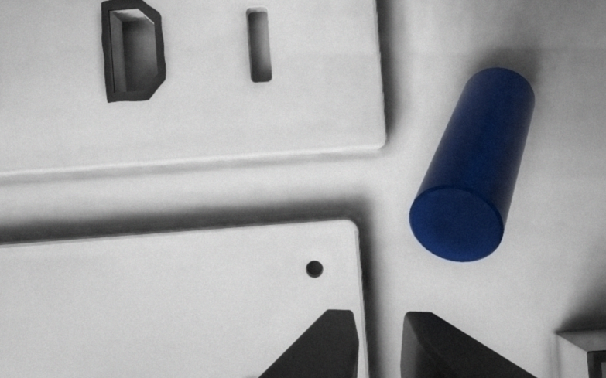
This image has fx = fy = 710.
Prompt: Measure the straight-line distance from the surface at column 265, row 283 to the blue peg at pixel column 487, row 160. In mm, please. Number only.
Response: 58

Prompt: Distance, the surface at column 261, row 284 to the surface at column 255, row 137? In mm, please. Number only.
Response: 32

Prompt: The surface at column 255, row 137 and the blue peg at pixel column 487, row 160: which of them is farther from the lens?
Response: surface at column 255, row 137

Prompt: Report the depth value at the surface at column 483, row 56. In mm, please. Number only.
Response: 163

